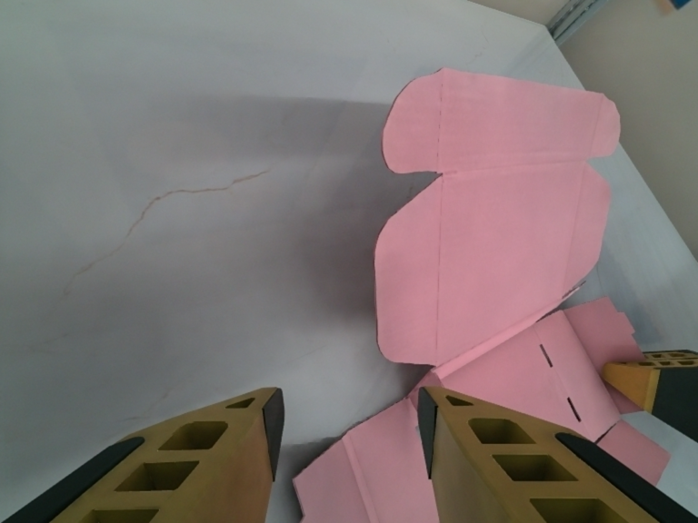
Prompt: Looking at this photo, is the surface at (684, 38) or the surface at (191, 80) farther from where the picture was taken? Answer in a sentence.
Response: The surface at (684, 38) is deeper.

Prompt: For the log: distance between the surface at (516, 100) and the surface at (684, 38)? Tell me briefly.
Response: 644mm

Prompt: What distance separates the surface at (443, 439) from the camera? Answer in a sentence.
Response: The depth is 71mm.

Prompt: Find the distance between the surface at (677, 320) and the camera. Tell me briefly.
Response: Approximately 383mm.

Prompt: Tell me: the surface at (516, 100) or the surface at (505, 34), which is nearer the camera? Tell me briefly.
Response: Should be the surface at (516, 100).

